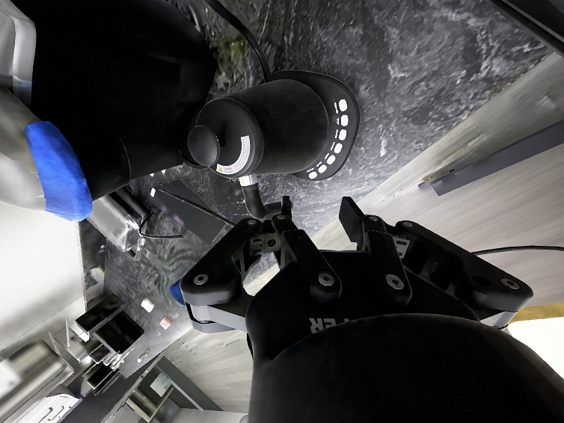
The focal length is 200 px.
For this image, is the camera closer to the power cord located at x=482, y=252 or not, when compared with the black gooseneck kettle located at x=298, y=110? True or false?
False
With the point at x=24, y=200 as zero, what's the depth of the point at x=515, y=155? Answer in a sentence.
That's about 63.5 cm.
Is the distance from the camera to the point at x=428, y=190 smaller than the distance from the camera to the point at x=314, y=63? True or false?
False
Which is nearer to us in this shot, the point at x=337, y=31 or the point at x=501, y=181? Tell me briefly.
Looks like the point at x=337, y=31.
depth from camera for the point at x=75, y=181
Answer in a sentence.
It's 20.0 cm away.
